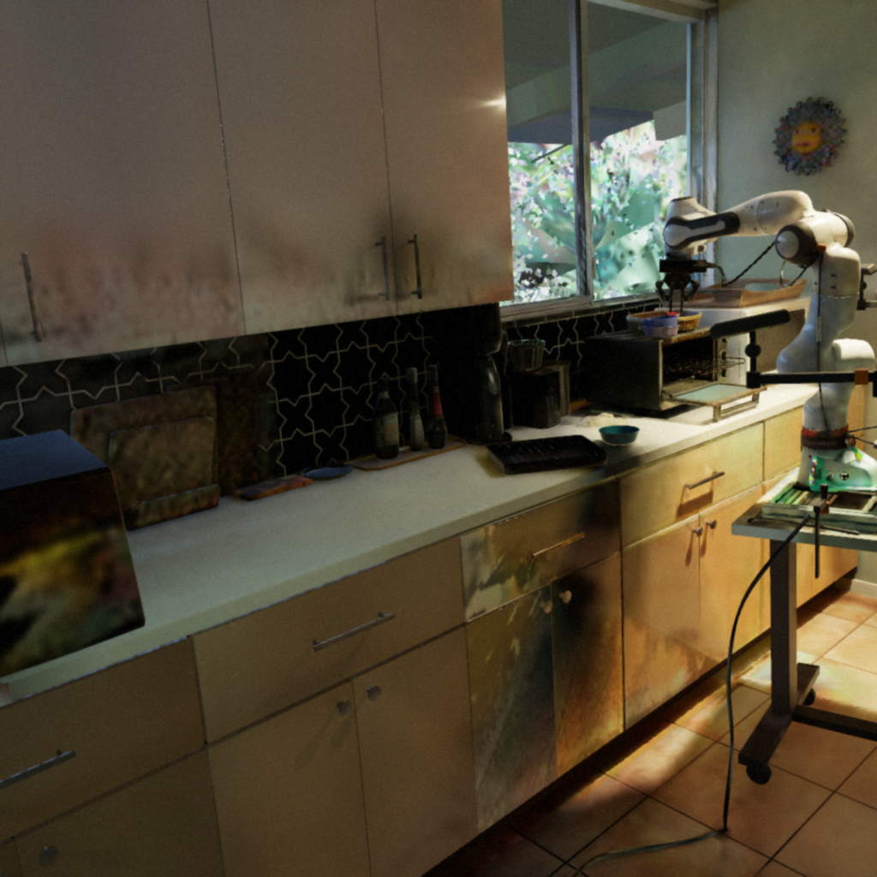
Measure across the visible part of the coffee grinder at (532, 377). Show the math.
Real span ≈ 30.4 cm
Opposite edges: (531, 340), (534, 428)
Span in pixels = √((534 − 531)² + (428 − 340)²) = 88 px
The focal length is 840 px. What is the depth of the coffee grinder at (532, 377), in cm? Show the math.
Distance = focal length × real span ÷ span in pixels = 840 × 30.4 ÷ 88 = 290.2 cm
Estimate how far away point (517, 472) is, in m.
2.203
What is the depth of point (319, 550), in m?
1.739
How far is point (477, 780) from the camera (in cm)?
203.0
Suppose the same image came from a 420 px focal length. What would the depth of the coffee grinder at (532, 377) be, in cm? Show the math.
Distance = focal length × real span ÷ span in pixels = 420 × 30.4 ÷ 88 = 145.1 cm
